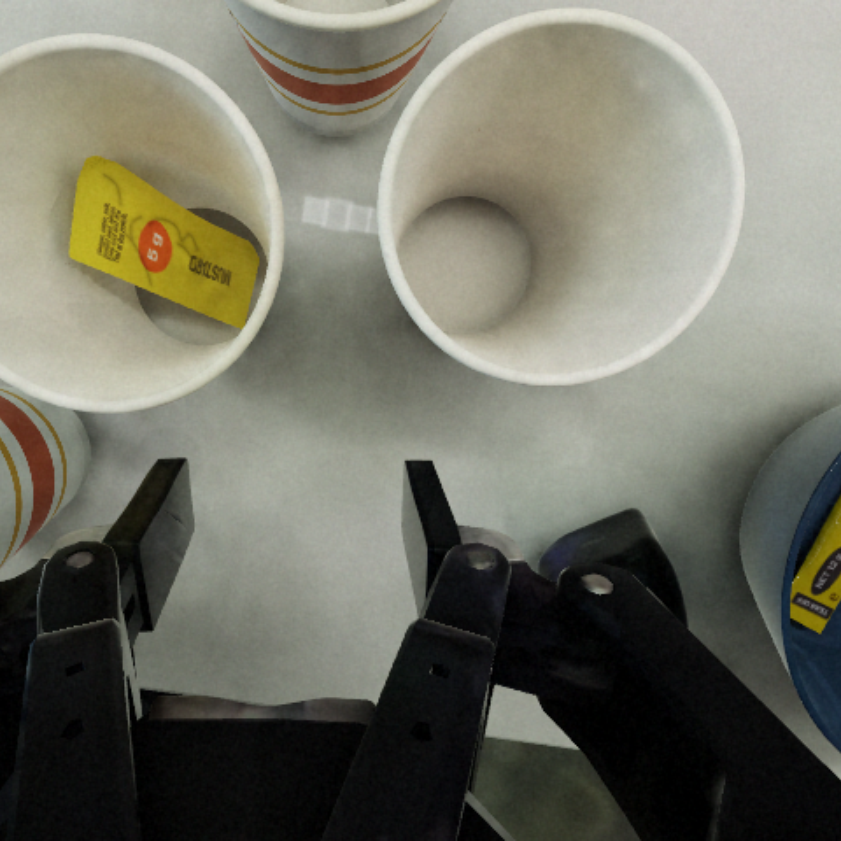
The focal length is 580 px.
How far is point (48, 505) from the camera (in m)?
0.21
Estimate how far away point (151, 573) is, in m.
0.12
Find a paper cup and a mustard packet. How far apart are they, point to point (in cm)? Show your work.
Paper cup: at (507, 260), depth ~ 24.7 cm
Mustard packet: at (132, 242), depth ~ 20.1 cm
Offset in the image plane ~ 14.4 cm
Depth offset = 24.7 - 20.1 = 4.6 cm
Distance = sqrt(offset in the image plane**2 + depth offset**2) = sqrt(14.4**2 + 4.6**2) = 15.1 cm
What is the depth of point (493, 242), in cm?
24.6
